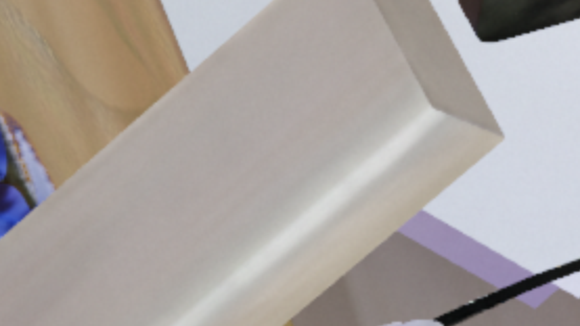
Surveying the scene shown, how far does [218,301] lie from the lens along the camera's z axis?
497 millimetres

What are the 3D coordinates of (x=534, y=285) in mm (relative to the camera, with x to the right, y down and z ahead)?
(83, 41, 1534)

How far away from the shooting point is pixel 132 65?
0.85 m

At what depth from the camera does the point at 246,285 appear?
19.54 inches

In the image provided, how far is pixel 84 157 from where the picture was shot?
2.666 feet

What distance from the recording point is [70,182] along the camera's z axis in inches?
20.11

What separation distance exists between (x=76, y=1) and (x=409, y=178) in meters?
0.37

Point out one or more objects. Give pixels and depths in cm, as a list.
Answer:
- short wooden building plank (298, 130): 49.3 cm

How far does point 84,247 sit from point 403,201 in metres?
0.04

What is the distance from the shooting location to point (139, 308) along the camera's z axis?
19.72 inches

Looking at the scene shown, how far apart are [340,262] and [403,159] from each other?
0.02 m

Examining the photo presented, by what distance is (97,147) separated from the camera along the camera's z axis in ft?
2.69

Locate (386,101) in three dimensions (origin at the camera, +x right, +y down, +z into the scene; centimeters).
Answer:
(1.0, -0.7, 48.7)

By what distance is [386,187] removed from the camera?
1.614ft
